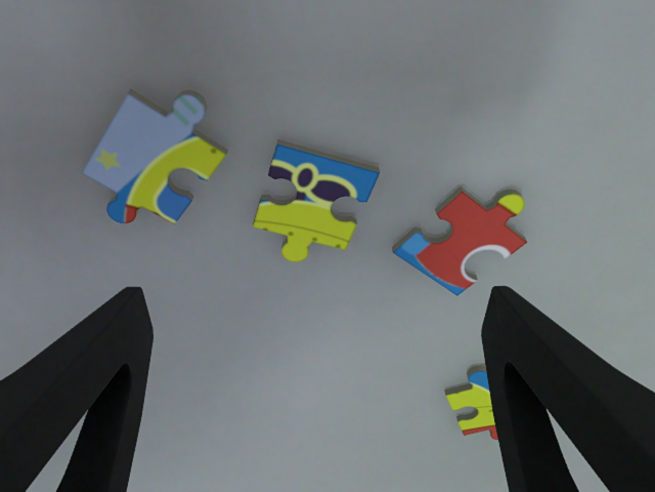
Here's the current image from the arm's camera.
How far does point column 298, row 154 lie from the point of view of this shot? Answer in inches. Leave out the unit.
5.9
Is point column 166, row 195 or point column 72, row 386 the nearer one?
point column 72, row 386
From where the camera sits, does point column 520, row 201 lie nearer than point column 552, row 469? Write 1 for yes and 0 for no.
0
